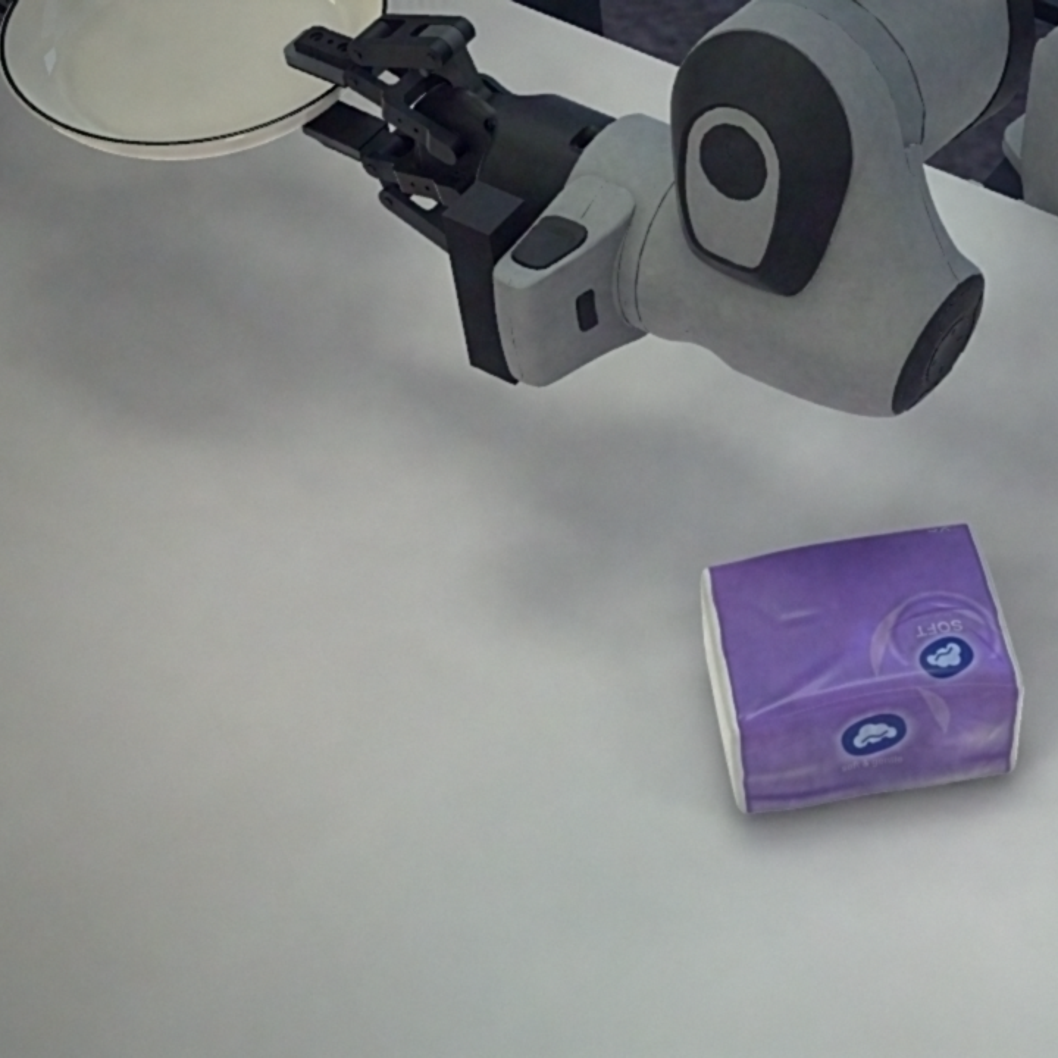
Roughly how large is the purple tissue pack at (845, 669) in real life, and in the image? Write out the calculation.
Real span ≈ 12.8 cm
Edge pixels: (712, 691), (1010, 642)
Span in pixels = √((1010 − 712)² + (691 − 642)²) = 302 px
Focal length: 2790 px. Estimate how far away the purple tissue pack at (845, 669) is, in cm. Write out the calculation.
Depth = focal length × real span / span in pixels = 2790 × 12.8 / 302 = 118.3 cm
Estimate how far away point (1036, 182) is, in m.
1.479
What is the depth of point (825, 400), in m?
1.180
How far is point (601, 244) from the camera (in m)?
1.179
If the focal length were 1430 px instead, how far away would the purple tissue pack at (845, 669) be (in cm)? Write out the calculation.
Depth = focal length × real span / span in pixels = 1430 × 12.8 / 302 = 60.6 cm
